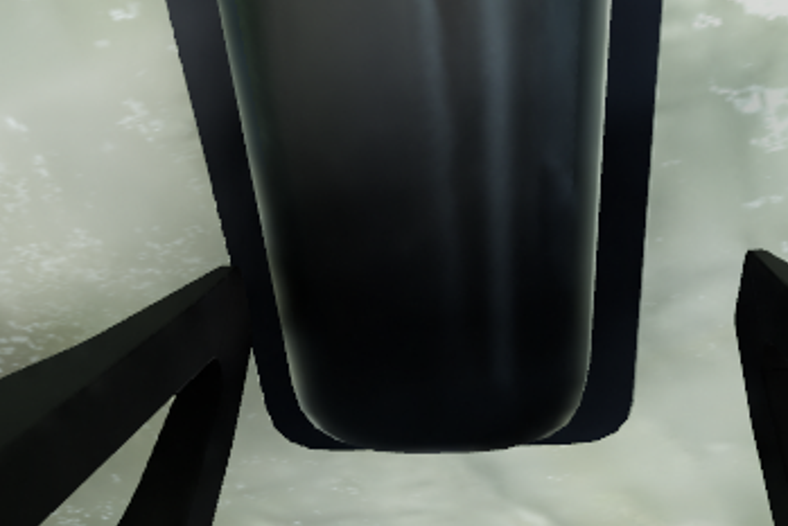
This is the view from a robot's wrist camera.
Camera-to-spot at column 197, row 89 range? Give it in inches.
5.4

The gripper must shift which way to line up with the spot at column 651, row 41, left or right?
right

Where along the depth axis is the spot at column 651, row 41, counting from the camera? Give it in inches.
5.3

